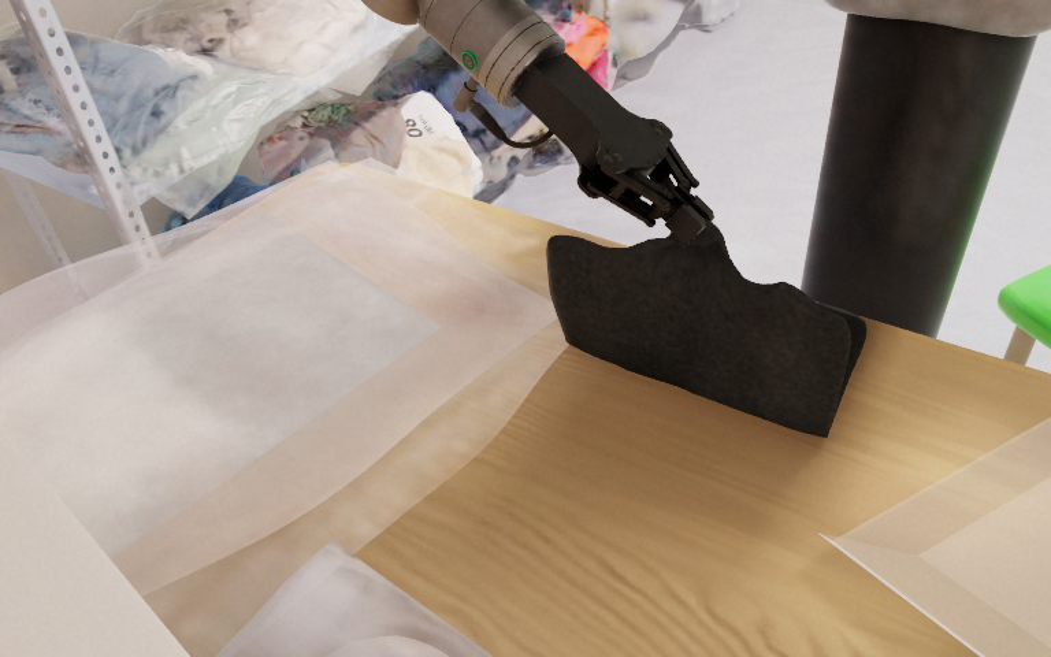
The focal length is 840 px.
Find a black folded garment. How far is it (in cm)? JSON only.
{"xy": [771, 362], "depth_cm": 54.4}
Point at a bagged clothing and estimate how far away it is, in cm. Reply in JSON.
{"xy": [121, 134], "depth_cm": 117.8}
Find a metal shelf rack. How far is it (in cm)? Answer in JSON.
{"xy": [117, 193], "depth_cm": 118.9}
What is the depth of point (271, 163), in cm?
172.5
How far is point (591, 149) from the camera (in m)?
0.510
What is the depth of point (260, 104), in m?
1.290
